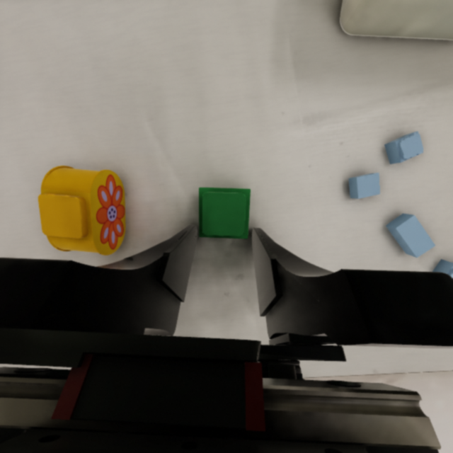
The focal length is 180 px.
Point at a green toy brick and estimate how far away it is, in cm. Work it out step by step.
Pixel: (223, 222)
Edge pixels: (199, 212), (249, 213)
Apparent span = sqrt((249 - 199)^2 + (213 - 212)^2) = 50 px
Actual span ≈ 3.2 cm
Distance from the camera = focal length * actual span / apparent span = 180 * 3.2 / 50 = 11.5 cm
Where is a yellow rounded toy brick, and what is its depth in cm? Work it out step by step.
Pixel: (93, 206)
Edge pixels: (78, 251), (86, 169)
Apparent span = sqrt((86 - 78)^2 + (251 - 169)^2) = 82 px
Actual span ≈ 5.7 cm
Distance from the camera = focal length * actual span / apparent span = 180 * 5.7 / 82 = 12.5 cm
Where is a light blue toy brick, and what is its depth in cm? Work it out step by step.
Pixel: (413, 236)
Edge pixels: (397, 217), (423, 253)
Apparent span = sqrt((423 - 397)^2 + (253 - 217)^2) = 44 px
Actual span ≈ 3.4 cm
Distance from the camera = focal length * actual span / apparent span = 180 * 3.4 / 44 = 13.9 cm
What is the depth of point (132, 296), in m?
0.063
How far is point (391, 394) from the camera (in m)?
0.030
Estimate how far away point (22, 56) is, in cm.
13.4
